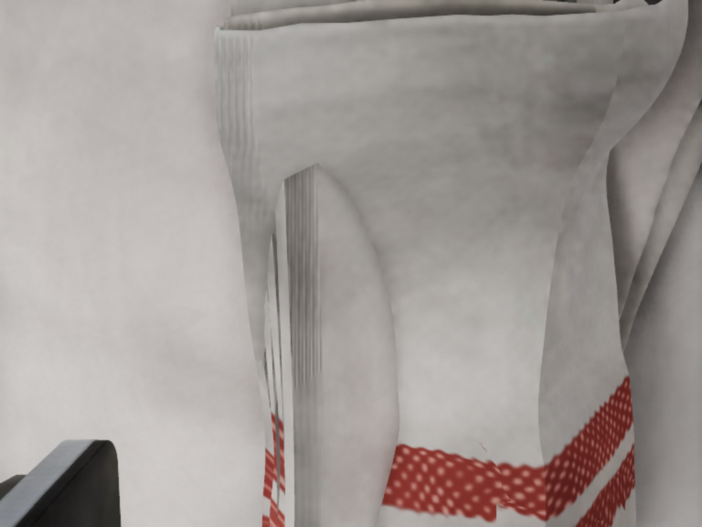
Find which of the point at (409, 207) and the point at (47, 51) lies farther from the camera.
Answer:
the point at (47, 51)
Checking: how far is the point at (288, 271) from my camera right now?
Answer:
11.2 cm
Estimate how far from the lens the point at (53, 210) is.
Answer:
14.8 cm
